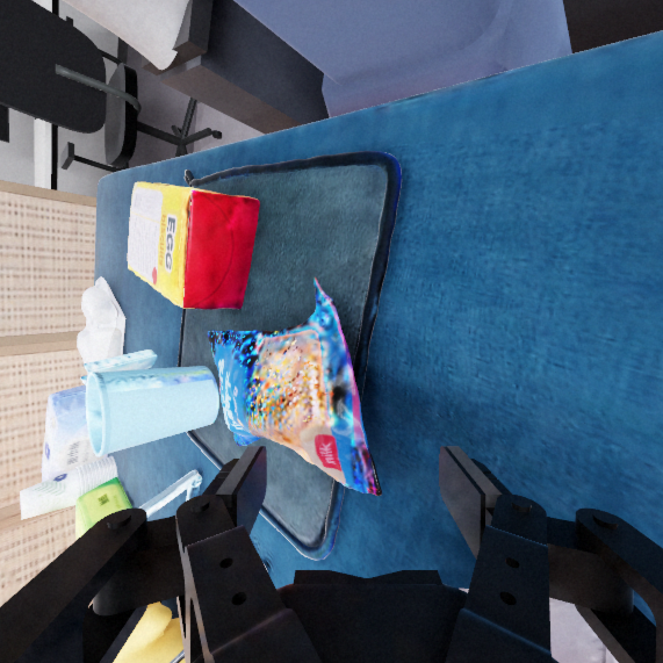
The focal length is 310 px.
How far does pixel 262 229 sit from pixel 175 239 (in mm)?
71

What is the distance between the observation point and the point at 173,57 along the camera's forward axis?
14.18 inches

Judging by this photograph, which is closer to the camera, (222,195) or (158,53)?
(222,195)

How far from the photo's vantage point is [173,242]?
0.839 feet

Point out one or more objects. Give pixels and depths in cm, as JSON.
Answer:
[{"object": "wire rack", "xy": [173, 490], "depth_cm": 36.6}, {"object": "translucent white package", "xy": [109, 341], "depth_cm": 57.5}, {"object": "blue snack bag", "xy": [304, 364], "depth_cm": 19.0}, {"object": "light blue cup", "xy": [166, 410], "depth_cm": 29.6}]

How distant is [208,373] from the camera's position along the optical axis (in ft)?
1.11

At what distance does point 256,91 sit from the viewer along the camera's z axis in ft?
1.31

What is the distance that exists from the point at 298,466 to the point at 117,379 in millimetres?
180

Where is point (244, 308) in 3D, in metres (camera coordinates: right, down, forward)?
(-0.082, -0.024, 0.293)

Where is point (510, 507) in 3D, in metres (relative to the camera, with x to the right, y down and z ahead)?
(0.050, 0.048, 0.087)

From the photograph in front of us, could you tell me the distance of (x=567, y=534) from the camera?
0.273 feet

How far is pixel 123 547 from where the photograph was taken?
0.08 meters

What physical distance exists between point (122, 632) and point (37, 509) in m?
0.75

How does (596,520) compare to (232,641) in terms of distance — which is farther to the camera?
(596,520)

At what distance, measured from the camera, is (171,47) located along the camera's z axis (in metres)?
0.35

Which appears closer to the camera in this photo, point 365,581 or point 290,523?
point 365,581

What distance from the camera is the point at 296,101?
0.44 meters

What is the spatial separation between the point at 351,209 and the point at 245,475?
6.41 inches
